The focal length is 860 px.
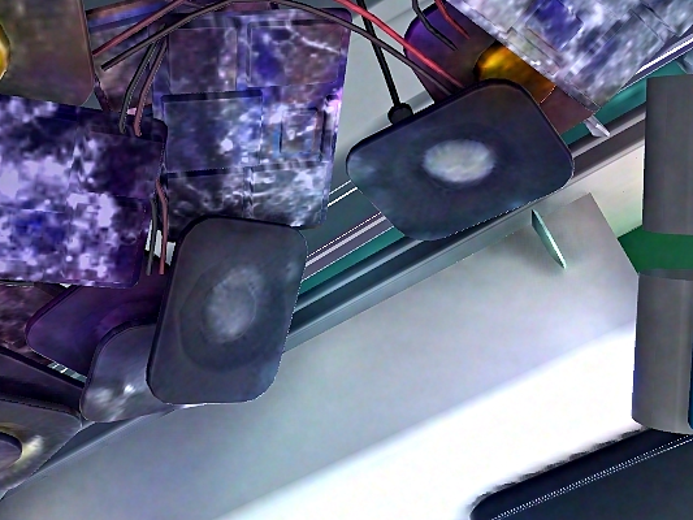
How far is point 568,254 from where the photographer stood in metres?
0.237

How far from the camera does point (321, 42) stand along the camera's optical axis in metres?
0.181

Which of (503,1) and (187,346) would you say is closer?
(503,1)

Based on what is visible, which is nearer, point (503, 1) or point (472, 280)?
point (503, 1)

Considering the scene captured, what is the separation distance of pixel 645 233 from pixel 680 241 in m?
0.017

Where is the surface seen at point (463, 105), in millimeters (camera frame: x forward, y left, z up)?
(191, -26, 34)

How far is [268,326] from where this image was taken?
0.221m

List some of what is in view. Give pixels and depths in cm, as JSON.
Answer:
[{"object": "speaker", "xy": [516, 147], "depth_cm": 19.9}]

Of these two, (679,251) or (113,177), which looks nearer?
(113,177)

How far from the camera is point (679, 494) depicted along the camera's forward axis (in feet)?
0.934

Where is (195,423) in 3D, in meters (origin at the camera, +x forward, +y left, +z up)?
(0.267, 0.047, -0.051)

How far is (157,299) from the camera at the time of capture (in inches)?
8.58

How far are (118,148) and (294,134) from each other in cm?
4.1

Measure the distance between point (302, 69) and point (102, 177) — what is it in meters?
0.049

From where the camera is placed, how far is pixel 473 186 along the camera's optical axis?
21.1 cm

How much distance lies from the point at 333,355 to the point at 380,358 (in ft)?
0.052

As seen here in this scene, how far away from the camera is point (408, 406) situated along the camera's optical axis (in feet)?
0.775

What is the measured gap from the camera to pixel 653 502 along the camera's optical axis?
0.284 meters
